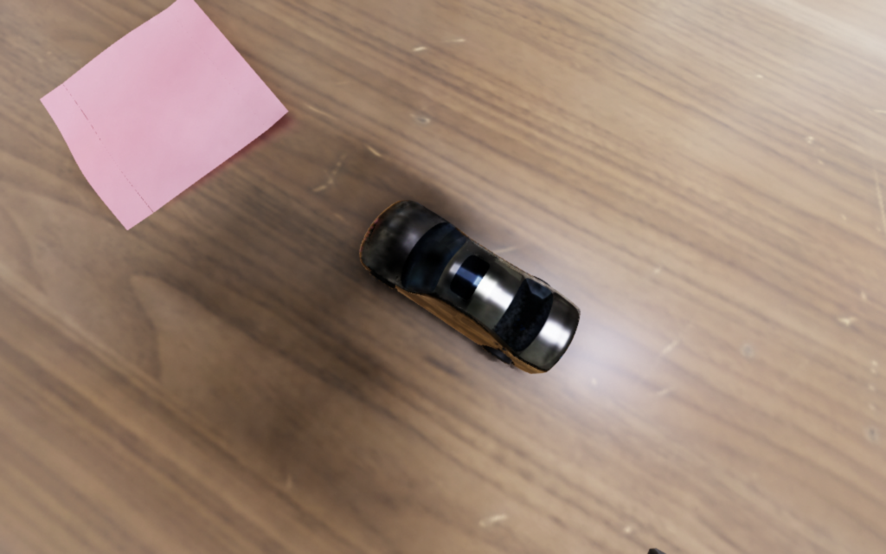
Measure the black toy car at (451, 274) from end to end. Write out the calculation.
Real size ≈ 7.2 cm
Endpoints: (372, 222), (566, 349)
Size in pixels = √((566 − 372)² + (349 − 222)²) = 232 px
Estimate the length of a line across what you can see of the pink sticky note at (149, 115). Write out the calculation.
Real size ≈ 7.6 cm
Endpoints: (79, 168), (237, 51)
Size in pixels = √((237 − 79)² + (168 − 51)²) = 197 px
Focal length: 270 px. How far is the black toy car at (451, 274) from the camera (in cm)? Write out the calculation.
Distance = focal length × real size / size in pixels = 270 × 7.2 / 232 = 8.4 cm
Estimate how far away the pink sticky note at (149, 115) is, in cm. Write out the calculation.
Distance = focal length × real size / size in pixels = 270 × 7.6 / 197 = 10.4 cm
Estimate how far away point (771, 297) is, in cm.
9.8
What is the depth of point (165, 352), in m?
0.094
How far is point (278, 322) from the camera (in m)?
0.096
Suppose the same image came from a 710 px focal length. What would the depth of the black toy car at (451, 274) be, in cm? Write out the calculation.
Distance = focal length × real size / size in pixels = 710 × 7.2 / 232 = 22.0 cm
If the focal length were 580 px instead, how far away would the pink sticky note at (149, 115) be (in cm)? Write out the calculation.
Distance = focal length × real size / size in pixels = 580 × 7.6 / 197 = 22.4 cm
